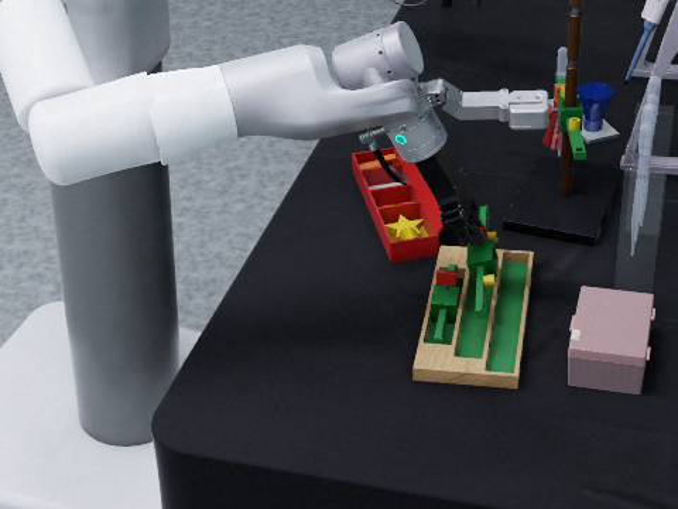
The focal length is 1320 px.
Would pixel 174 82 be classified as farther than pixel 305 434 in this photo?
No

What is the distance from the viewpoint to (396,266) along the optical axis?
165.0cm

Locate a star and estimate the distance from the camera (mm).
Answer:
(401, 232), 1670 mm

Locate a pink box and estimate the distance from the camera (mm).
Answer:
[623,325], 1444 mm

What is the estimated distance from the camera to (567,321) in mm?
1542

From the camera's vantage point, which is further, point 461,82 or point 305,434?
point 461,82

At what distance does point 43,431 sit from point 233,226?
1031 mm

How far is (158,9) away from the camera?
5.799 ft

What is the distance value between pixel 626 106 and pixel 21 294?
149.5 centimetres

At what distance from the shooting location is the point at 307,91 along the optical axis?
1.328 m

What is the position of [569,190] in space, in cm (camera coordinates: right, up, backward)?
(30.2, 8.4, -172.3)

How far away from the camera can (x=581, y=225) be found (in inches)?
65.87

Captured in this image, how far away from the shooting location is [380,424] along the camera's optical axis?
4.645ft

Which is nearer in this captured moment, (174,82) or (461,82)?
(174,82)

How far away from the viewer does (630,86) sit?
78.62 inches

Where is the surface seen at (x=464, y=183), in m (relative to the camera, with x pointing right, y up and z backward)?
(0.142, 0.081, -1.498)

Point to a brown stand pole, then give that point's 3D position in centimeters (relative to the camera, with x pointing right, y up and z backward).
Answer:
(567, 188), at (29.8, 8.6, -172.0)

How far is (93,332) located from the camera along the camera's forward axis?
1978 millimetres

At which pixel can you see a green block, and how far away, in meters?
(448, 297), 1.540 meters

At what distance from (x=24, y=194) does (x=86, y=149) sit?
200.5 centimetres

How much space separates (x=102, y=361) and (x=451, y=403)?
0.743 meters
